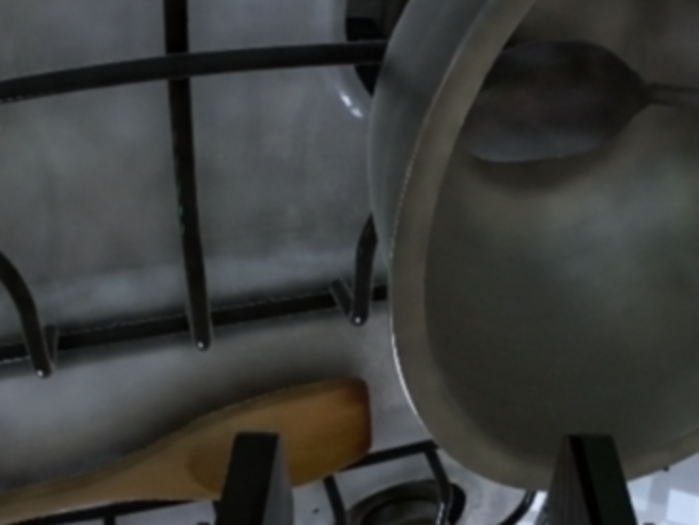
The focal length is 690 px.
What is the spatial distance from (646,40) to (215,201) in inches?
6.62

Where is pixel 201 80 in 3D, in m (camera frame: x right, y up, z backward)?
(-0.052, 0.064, -0.234)

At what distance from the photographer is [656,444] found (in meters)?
0.188

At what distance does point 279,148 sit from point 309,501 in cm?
23.0

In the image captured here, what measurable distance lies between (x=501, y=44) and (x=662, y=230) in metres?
0.162

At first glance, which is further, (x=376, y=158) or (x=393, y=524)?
(x=393, y=524)

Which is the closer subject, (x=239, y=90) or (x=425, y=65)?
(x=425, y=65)

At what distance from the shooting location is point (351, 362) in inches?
11.82

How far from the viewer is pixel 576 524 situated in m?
0.086

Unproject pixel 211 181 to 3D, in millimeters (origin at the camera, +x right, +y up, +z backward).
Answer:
(-52, 31, -258)

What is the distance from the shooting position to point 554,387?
0.203 meters

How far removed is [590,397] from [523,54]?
0.106m

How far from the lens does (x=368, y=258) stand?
0.233 m

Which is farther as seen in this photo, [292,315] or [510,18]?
[292,315]

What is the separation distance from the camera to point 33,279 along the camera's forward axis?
25.5 cm

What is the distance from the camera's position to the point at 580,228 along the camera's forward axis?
23.8 cm

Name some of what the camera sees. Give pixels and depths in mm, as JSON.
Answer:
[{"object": "stove grate", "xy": [52, 84], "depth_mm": 168}, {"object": "wooden spoon", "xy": [300, 414], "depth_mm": 285}]

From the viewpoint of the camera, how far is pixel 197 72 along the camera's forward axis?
180 mm
